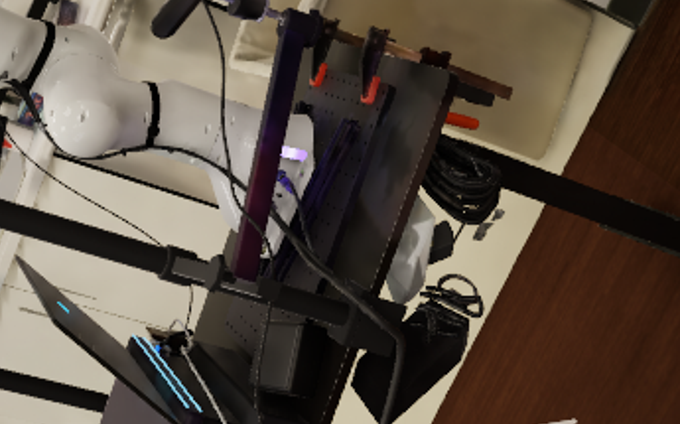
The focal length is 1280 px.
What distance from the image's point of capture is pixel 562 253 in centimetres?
275.5

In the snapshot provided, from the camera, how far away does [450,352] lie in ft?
5.922

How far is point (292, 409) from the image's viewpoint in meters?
1.789

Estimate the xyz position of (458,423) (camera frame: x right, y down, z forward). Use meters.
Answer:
(0.272, 0.484, 2.914)

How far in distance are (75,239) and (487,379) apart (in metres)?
1.512

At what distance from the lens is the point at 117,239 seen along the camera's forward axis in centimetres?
156.6

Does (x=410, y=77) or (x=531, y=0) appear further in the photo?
(x=531, y=0)

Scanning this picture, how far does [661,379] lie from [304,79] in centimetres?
87.1

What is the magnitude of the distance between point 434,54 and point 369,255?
331mm

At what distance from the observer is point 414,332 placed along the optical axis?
5.978 ft

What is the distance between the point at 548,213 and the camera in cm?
284.6

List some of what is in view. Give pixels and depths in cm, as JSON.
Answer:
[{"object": "clamp", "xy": [468, 87], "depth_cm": 189.2}]

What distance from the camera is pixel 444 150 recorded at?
186.6 centimetres

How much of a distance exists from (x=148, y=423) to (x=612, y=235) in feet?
3.888

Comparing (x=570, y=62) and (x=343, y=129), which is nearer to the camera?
(x=343, y=129)

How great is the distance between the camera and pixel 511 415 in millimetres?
2741

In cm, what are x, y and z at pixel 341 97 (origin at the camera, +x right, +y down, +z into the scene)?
(0.3, -17.2, 194.3)

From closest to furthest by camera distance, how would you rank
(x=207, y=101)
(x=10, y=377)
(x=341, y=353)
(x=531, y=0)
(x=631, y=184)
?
(x=341, y=353)
(x=207, y=101)
(x=10, y=377)
(x=631, y=184)
(x=531, y=0)
